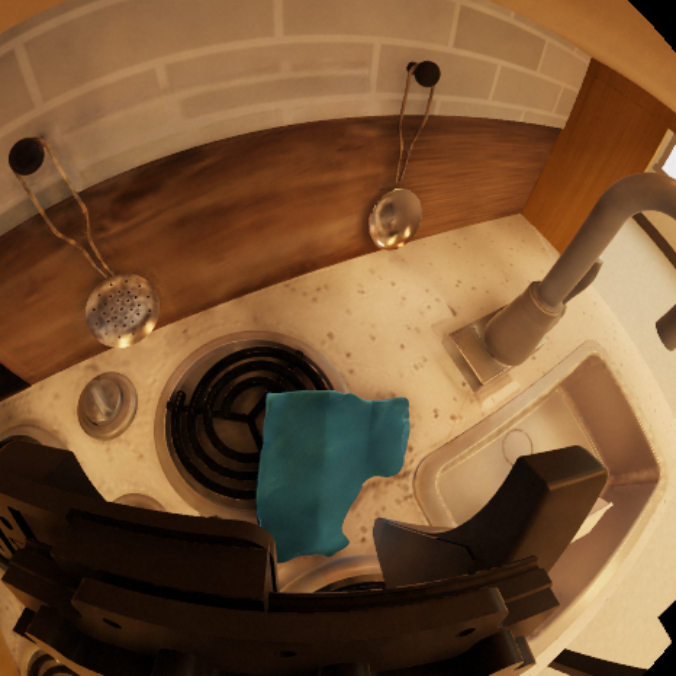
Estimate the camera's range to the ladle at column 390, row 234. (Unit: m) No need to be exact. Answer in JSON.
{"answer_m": 0.26}
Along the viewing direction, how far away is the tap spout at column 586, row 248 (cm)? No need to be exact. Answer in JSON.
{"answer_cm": 14}
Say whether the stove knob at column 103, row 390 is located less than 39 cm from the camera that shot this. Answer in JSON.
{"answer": true}
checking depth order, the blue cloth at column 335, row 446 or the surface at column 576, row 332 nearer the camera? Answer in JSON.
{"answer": "blue cloth at column 335, row 446"}
